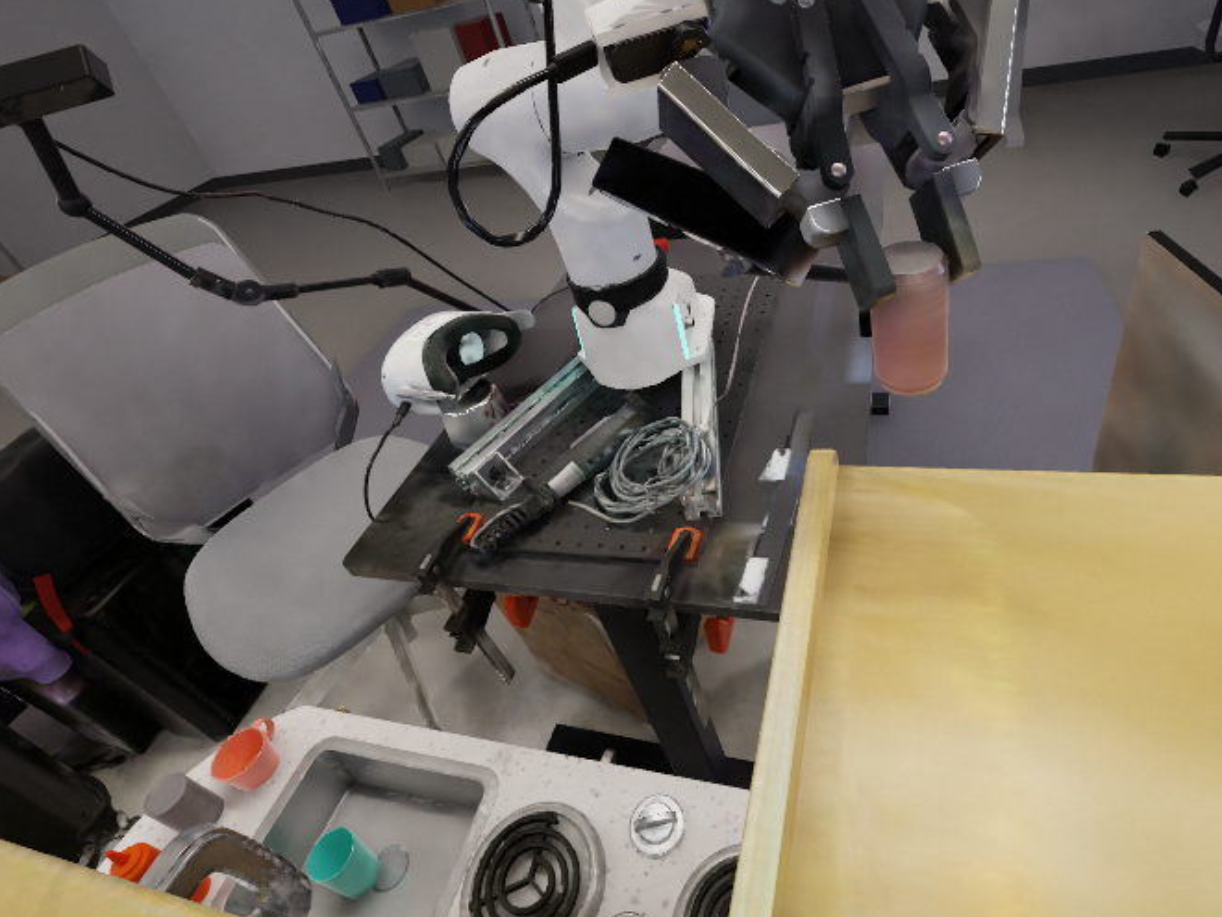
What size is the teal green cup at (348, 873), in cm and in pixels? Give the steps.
Physical span ≈ 7.7 cm
Edges: (316, 841), (368, 892)
Span in the image = √((368 - 316)² + (892 - 841)²) = 73 px
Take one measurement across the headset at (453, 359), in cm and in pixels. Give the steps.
Physical span ≈ 11.1 cm
Edges: (420, 322), (475, 383)
Span in the image = √((475 - 420)² + (383 - 322)²) = 82 px
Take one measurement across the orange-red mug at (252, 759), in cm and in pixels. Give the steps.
Physical span ≈ 6.5 cm
Edges: (230, 737), (270, 777)
Span in the image = √((270 - 230)² + (777 - 737)²) = 57 px
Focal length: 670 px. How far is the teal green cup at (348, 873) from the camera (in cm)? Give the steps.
Distance from the camera = focal length · physical span / span in the image = 670 · 7.7 / 73 = 70.7 cm
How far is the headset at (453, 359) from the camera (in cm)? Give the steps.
Distance from the camera = focal length · physical span / span in the image = 670 · 11.1 / 82 = 90.7 cm
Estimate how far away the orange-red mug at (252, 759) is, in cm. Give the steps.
Distance from the camera = focal length · physical span / span in the image = 670 · 6.5 / 57 = 76.4 cm
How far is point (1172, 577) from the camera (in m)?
0.254
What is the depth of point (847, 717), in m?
0.239
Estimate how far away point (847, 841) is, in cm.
21.0
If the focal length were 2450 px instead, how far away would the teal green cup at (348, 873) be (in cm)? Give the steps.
Distance from the camera = focal length · physical span / span in the image = 2450 · 7.7 / 73 = 258.4 cm
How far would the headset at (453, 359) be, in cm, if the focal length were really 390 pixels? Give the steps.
Distance from the camera = focal length · physical span / span in the image = 390 · 11.1 / 82 = 52.8 cm
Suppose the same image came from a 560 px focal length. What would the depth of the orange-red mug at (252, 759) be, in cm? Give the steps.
Distance from the camera = focal length · physical span / span in the image = 560 · 6.5 / 57 = 63.9 cm
